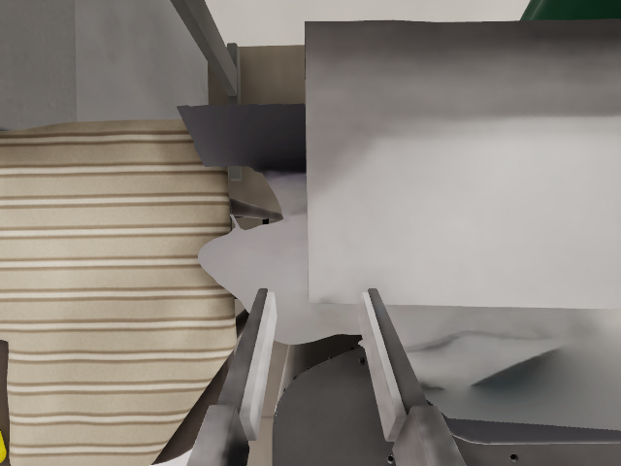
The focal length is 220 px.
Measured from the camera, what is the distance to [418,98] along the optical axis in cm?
13.3

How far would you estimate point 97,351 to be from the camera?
0.563 feet

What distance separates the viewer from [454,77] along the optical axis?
0.13m

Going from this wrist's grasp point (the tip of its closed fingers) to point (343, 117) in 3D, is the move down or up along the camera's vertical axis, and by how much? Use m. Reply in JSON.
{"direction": "up", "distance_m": 0.102}

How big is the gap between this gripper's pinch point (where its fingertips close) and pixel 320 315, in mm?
37

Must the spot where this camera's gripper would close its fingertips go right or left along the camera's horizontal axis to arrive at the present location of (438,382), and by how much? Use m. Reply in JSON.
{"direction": "right", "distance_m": 0.076}

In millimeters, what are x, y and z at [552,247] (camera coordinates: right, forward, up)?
(141, 131, -8)

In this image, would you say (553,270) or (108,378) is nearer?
(553,270)

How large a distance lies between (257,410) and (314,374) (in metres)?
0.34

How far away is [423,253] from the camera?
0.433 ft

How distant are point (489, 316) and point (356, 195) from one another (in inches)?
4.37

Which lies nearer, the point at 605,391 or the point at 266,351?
the point at 266,351

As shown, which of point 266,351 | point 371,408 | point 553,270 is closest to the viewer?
point 266,351

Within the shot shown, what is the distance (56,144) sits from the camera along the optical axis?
0.566 feet

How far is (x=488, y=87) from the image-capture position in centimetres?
13.3

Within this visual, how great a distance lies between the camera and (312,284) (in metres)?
0.13

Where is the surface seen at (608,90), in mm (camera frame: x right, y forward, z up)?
(177, 132, 84)

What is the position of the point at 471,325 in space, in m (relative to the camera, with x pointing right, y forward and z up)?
(0.099, 0.138, -0.057)

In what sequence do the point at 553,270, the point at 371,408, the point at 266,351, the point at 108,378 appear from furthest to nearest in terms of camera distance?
the point at 371,408, the point at 108,378, the point at 553,270, the point at 266,351

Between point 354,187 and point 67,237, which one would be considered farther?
point 67,237

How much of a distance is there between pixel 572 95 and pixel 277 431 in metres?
0.50

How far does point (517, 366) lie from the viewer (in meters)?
0.14

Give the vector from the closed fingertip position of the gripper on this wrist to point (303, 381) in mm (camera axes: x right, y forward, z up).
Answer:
(-15, 250, -203)

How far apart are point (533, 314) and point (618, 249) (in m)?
0.06

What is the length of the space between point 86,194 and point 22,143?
6.5cm

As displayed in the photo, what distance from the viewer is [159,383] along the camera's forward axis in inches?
6.77

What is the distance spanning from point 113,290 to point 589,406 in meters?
0.33
